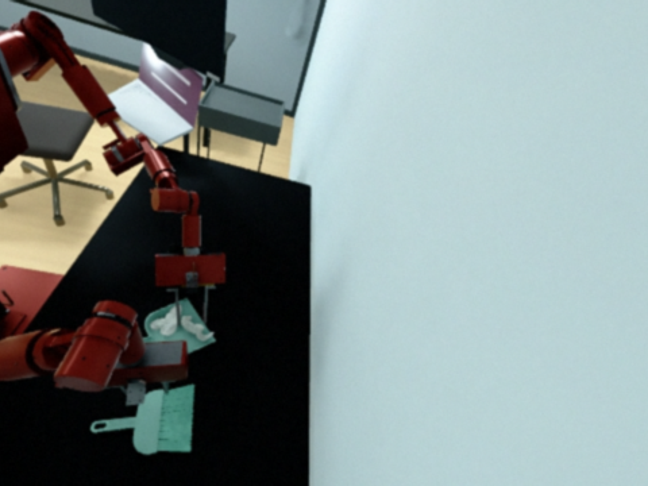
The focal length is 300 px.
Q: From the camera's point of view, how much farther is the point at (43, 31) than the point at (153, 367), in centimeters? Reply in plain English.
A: Around 15.6 cm deeper.
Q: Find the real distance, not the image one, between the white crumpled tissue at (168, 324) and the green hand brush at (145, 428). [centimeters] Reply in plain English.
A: Around 23.8 cm, point to point.
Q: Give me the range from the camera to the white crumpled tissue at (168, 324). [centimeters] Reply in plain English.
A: Roughly 72.5 cm from the viewpoint.
